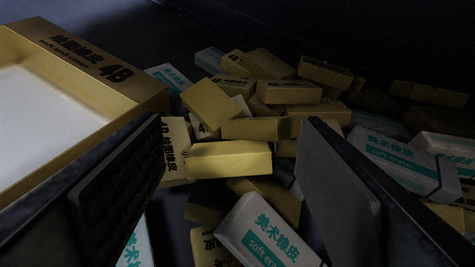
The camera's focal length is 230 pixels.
Please state the horizontal and vertical adjustment that aligns the gripper's axis with the surface at (87, 14).
Answer: In its own frame, the gripper should go toward the surface at (87, 14) by 15.1 cm to the left and 6.2 cm up.
Compute the distance between the fingertips and the surface at (257, 101).
Answer: The gap from the gripper tips to the surface at (257, 101) is around 7.0 cm.
would 10 cm of forward travel leave the gripper short of the surface at (87, 14)
Answer: Yes.
